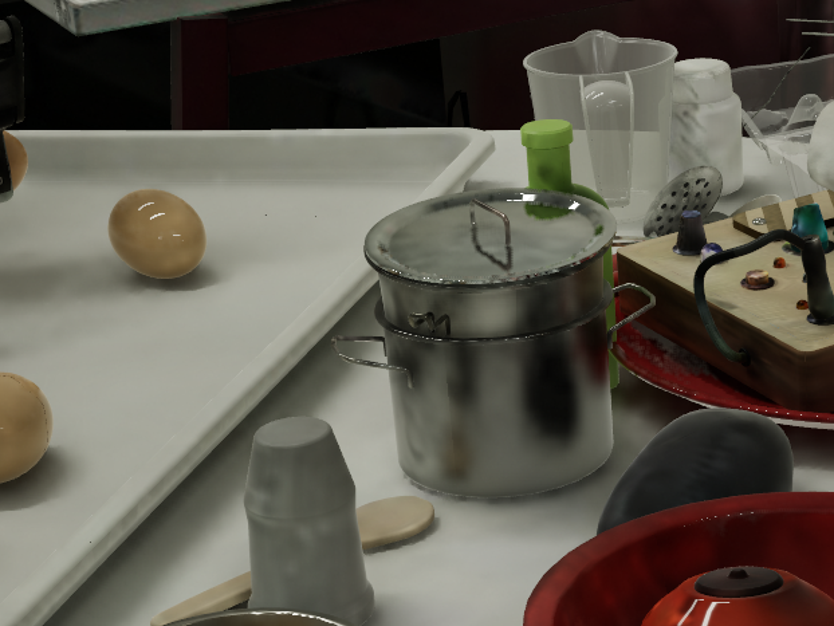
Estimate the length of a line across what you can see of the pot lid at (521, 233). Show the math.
Real size ≈ 9.9 cm
Opposite edges: (365, 245), (616, 227)
Size in the image = √((616 − 365)² + (245 − 227)²) = 252 px
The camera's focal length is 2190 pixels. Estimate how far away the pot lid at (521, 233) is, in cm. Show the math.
Distance from the camera = focal length × real size ÷ size in the image = 2190 × 9.9 ÷ 252 = 86.0 cm
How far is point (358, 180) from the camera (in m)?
1.285
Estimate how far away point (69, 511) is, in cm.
87.9
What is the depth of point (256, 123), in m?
2.728
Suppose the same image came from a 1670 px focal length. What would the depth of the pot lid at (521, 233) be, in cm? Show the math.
Distance from the camera = focal length × real size ÷ size in the image = 1670 × 9.9 ÷ 252 = 65.6 cm
